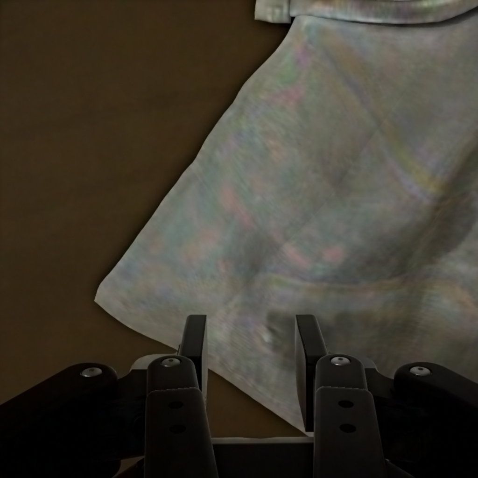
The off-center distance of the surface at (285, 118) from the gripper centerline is 11 mm to the right.
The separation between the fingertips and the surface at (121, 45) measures 120 mm.
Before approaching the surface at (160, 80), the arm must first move 34 mm to the left and 88 mm up.
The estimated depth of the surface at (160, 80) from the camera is 212 mm.
